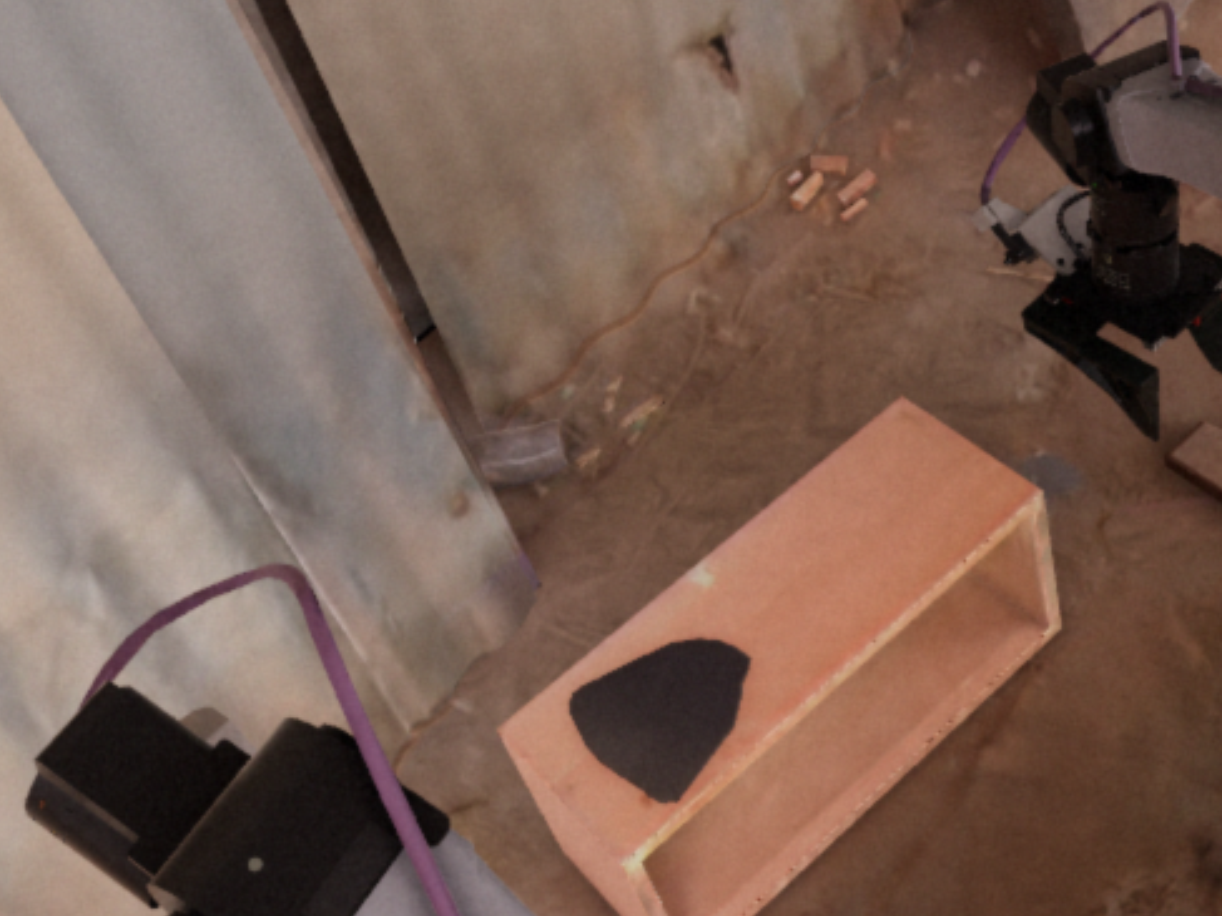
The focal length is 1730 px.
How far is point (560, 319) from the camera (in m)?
1.473
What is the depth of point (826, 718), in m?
1.175
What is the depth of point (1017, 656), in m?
1.179
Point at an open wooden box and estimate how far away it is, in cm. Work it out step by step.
Position in the image: (889, 580)
Edges: (577, 866), (1015, 474)
Size in pixels = √((1015 − 577)² + (866 − 474)²) = 588 px
Physical size ≈ 36.4 cm
Distance = focal length × physical size ÷ size in pixels = 1730 × 36.4 ÷ 588 = 107.1 cm
